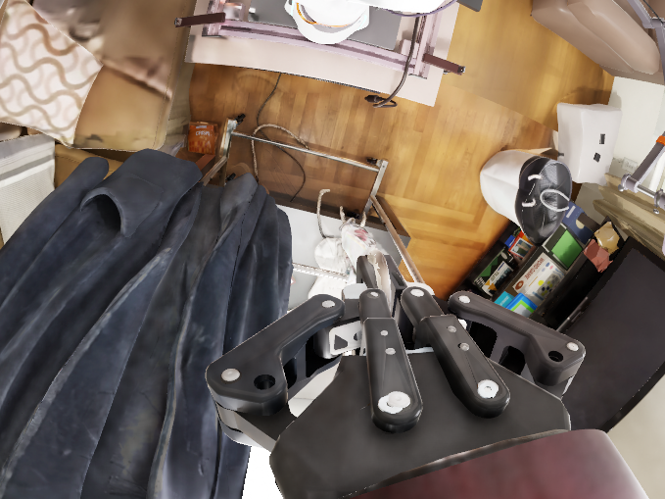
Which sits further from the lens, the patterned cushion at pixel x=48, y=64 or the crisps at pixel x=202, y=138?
The crisps

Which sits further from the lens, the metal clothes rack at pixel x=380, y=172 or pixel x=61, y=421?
The metal clothes rack at pixel x=380, y=172

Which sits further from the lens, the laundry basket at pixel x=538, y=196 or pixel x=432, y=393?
The laundry basket at pixel x=538, y=196

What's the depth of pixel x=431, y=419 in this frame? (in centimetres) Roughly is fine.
7 centimetres

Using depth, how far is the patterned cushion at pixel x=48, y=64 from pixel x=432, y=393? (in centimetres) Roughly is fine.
122 centimetres

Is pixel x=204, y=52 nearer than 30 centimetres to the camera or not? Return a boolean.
False

